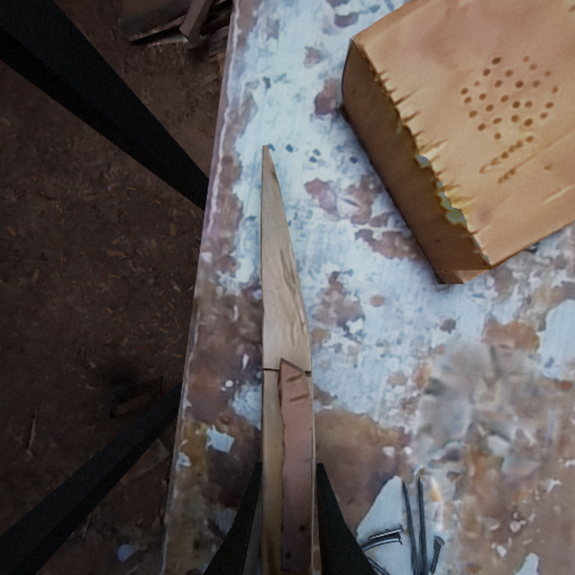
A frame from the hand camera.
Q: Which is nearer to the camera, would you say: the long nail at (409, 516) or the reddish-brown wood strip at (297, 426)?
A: The reddish-brown wood strip
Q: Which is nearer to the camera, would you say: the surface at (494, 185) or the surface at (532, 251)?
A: The surface at (494, 185)
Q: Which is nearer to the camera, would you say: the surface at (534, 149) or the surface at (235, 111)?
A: The surface at (534, 149)
